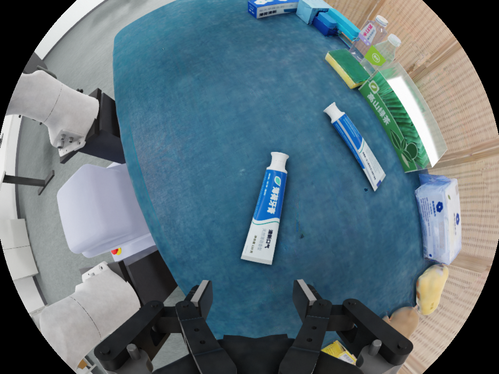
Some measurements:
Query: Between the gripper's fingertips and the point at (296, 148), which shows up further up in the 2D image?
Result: the point at (296, 148)
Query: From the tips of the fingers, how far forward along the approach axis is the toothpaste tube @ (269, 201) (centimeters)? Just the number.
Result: 15.5
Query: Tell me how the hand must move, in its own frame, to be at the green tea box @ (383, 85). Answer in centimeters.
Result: right by 28.4; up by 31.2; forward by 10.5
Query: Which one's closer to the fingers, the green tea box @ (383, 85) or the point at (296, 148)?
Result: point at (296, 148)
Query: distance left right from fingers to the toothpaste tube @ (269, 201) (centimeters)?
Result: right by 3.0
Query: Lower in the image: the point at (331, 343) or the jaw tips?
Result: the point at (331, 343)
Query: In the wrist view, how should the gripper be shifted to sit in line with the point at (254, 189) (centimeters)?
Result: right by 0.6; up by 9.5
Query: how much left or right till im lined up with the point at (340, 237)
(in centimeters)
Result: right by 18.1
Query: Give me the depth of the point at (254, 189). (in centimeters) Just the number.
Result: 32.0
